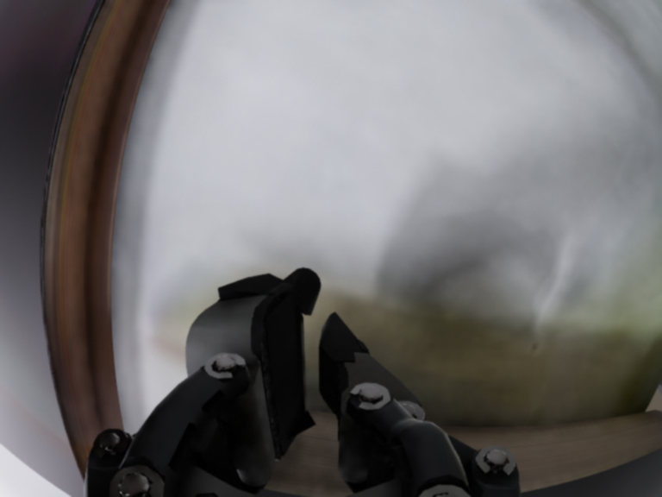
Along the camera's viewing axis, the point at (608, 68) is 4.9 inches out.
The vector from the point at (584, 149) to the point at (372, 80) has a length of 5.0 inches.
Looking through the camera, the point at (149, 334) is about 5.7 inches away.
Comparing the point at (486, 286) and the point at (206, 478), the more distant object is the point at (486, 286).
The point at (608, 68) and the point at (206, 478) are 10.5 inches apart.
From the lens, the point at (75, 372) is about 4.9 inches away.
